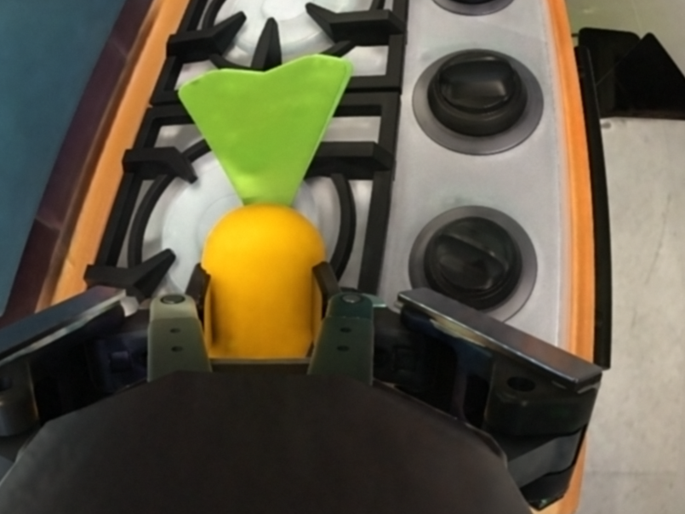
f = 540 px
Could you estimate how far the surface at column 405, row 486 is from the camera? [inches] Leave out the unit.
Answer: 1.6
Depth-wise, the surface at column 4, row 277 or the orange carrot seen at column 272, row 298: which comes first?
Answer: orange carrot seen at column 272, row 298
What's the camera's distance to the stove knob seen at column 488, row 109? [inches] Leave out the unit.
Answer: 8.4
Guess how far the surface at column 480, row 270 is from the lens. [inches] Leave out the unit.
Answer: 7.4
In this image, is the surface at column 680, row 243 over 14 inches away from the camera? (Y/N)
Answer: Y
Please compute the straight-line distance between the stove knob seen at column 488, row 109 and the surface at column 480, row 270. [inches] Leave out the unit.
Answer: 2.8
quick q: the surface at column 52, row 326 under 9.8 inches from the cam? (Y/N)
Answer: Y
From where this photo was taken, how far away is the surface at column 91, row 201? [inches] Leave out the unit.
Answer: 11.2
